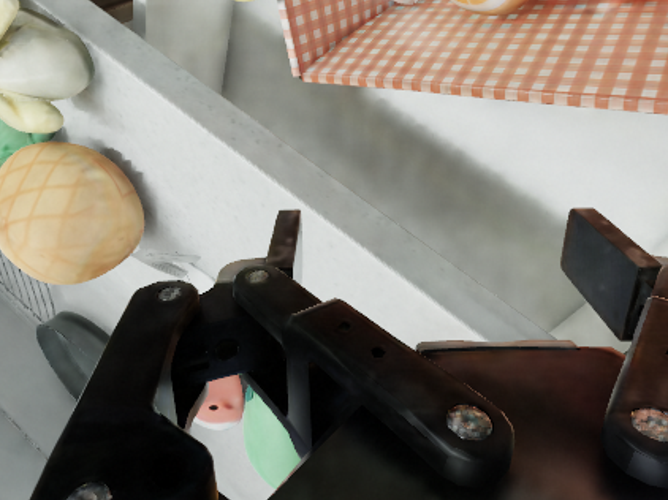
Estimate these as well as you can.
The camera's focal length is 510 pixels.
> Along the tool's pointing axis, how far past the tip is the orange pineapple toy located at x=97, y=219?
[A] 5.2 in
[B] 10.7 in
[A] 5.2 in
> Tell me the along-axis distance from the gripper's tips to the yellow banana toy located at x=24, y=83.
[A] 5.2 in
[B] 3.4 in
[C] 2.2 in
[A] 5.2 in
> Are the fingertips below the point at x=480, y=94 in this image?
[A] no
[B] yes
[B] yes
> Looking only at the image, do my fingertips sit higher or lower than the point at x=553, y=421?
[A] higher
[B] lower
[A] higher
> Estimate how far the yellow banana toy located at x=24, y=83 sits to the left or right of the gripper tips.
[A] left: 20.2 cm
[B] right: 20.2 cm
[A] left: 20.2 cm
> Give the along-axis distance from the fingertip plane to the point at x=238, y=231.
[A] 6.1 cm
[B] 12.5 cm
[B] 12.5 cm
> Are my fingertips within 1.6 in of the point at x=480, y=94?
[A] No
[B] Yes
[A] No
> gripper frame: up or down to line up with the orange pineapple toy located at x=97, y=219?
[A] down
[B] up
[A] down
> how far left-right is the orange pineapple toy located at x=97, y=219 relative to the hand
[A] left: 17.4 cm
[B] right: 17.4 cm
[A] left: 17.4 cm
